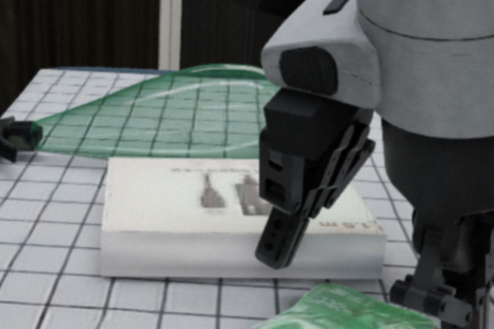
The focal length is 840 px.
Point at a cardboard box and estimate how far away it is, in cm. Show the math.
Position in the image: (225, 260)
Opposite edges: (100, 256), (383, 259)
Apparent span = √((383 − 100)² + (259 − 256)²) = 283 px
Physical span ≈ 20.1 cm
Distance = focal length × physical span ÷ apparent span = 840 × 20.1 ÷ 283 = 59.7 cm
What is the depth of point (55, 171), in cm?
80.7
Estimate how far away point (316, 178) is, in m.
0.520
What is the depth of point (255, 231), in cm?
58.9
